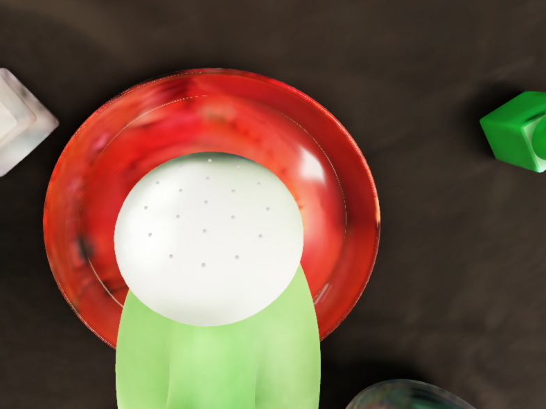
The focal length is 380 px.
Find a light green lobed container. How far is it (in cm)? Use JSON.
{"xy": [188, 296], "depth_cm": 6.3}
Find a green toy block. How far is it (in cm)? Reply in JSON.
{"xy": [535, 144], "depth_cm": 19.7}
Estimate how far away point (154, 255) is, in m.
0.064
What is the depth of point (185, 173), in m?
0.072
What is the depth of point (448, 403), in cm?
24.2
